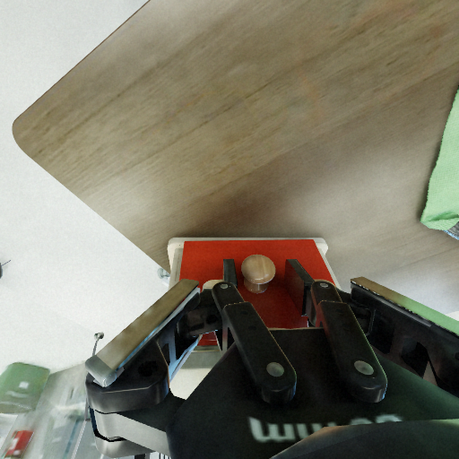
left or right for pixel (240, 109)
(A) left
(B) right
(A)
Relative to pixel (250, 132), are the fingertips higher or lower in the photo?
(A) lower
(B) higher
(A)
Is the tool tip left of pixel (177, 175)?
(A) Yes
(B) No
(B)
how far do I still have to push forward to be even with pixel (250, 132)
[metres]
0.013 metres
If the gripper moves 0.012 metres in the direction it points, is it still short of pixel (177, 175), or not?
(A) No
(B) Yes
(B)
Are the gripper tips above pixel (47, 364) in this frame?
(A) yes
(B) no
(A)
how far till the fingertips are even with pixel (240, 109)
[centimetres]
0.7 centimetres
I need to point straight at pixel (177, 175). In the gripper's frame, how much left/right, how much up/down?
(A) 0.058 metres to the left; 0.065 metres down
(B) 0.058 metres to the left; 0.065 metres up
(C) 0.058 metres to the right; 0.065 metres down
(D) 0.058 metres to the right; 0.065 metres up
(B)
